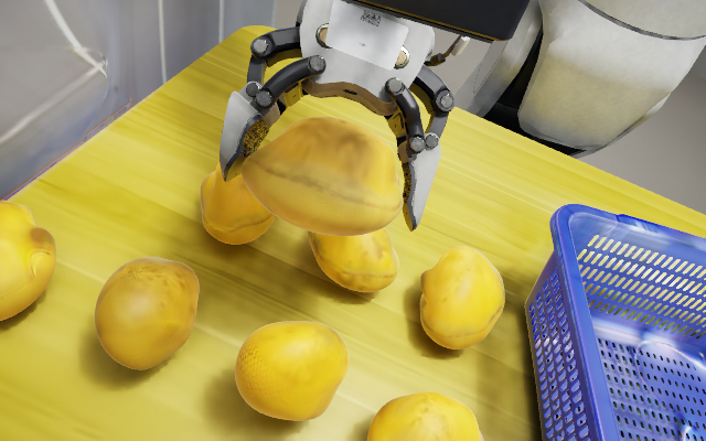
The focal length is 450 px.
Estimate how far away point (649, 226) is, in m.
0.377
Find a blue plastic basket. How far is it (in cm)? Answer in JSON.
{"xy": [585, 355], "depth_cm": 27.7}
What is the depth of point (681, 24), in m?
0.512
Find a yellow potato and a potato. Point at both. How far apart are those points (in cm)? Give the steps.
Yellow potato: at (270, 368), depth ≈ 24.7 cm
Potato: at (337, 193), depth ≈ 22.9 cm
Difference in the image plane ≈ 10.2 cm
Depth difference = 24.7 - 22.9 = 1.8 cm
Straight-line distance = √(difference in the image plane² + depth difference²) = √(10.2² + 1.8²) = 10.4 cm
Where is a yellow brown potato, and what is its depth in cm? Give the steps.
Location: (150, 290)
Edges: (134, 369), (156, 257)
Size in pixels = √((156 - 134)² + (369 - 257)²) = 114 px
Actual size ≈ 7.4 cm
Distance = focal length · actual size / size in pixels = 450 · 7.4 / 114 = 29.2 cm
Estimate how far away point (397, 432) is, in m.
0.277
